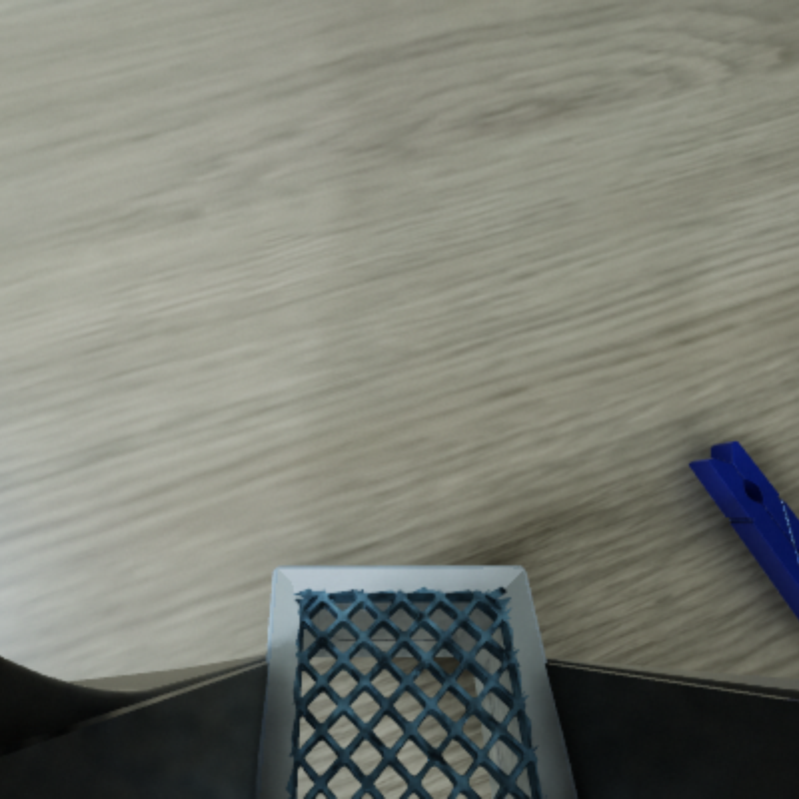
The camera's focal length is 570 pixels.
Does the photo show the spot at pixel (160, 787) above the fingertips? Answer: no
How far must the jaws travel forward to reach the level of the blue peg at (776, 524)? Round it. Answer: 0.04 meters
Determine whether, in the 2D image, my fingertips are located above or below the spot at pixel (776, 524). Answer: below
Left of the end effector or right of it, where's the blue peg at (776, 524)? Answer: right
